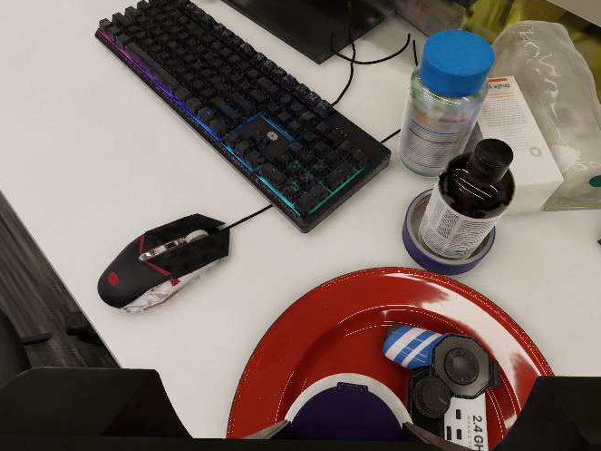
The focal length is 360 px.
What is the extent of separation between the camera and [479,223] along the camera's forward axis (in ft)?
0.847

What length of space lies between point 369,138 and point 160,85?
0.269 metres

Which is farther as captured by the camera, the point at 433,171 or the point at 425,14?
the point at 425,14

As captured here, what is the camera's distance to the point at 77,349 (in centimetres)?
111.3

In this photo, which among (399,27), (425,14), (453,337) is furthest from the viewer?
(399,27)

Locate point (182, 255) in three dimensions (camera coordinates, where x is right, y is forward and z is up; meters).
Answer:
(-0.104, 0.346, -0.028)

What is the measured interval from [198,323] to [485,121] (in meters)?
0.339

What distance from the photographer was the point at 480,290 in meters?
0.317

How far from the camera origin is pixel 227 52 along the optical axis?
47.0 centimetres

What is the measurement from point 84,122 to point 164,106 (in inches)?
3.73

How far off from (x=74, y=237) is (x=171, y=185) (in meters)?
0.105

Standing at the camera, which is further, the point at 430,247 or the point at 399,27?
the point at 399,27

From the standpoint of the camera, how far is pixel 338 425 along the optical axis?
0.444ft

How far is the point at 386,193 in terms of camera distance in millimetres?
380

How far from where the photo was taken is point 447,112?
0.296 metres

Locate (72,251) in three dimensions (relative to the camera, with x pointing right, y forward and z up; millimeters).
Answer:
(-223, 392, -27)

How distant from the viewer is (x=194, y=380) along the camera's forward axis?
0.316 metres
